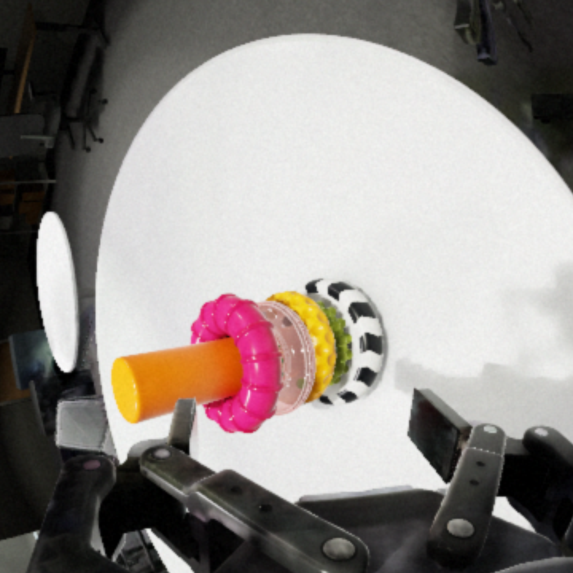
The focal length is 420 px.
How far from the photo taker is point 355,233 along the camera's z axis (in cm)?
33.7

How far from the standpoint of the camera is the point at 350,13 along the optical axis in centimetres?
151.2

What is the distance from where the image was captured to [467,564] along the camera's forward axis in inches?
2.55

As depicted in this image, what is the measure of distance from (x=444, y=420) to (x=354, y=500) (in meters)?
0.059

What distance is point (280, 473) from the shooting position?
0.424m

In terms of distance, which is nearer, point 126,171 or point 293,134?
point 293,134

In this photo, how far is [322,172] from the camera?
355mm

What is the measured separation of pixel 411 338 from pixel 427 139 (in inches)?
5.66

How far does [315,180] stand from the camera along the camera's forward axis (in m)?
0.361

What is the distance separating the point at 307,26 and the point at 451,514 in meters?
2.019

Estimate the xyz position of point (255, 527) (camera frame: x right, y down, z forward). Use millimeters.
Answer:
(-5, 46, 72)

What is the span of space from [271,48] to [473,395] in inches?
13.94

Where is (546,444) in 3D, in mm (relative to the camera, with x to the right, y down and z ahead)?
(82, 45, 108)

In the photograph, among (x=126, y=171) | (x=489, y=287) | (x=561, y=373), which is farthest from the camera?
(x=126, y=171)

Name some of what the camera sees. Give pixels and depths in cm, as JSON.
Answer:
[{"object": "pink ring", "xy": [255, 403], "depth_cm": 24.8}]

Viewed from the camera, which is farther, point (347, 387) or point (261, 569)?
point (347, 387)

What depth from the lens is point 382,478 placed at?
1.077ft

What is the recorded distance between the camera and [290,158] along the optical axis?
37.9 cm
